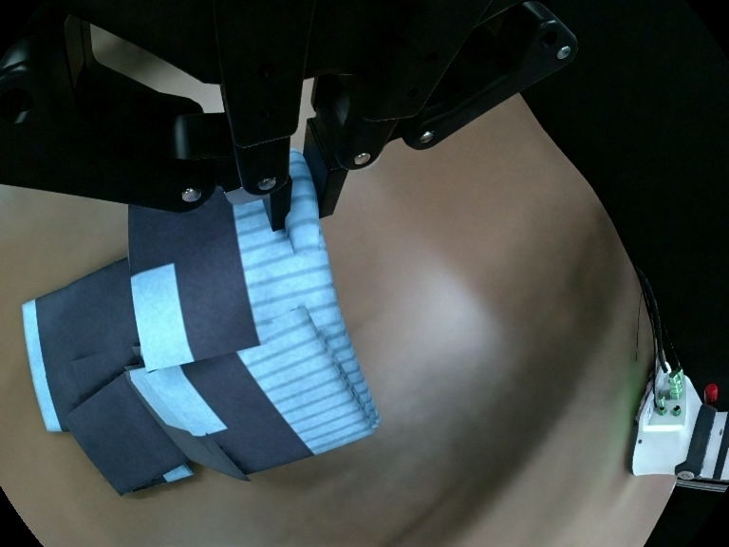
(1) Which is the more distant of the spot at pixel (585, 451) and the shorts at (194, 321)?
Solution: the spot at pixel (585, 451)
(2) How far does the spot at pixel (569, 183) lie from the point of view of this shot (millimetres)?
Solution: around 336 mm
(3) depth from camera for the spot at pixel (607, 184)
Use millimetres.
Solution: around 331 mm
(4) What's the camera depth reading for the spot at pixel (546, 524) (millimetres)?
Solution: around 220 mm
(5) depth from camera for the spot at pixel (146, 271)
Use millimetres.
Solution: around 94 mm
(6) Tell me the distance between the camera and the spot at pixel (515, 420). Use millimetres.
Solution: around 235 mm
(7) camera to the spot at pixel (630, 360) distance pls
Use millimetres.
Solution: around 314 mm
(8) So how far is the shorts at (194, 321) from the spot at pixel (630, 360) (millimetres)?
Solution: around 553 mm
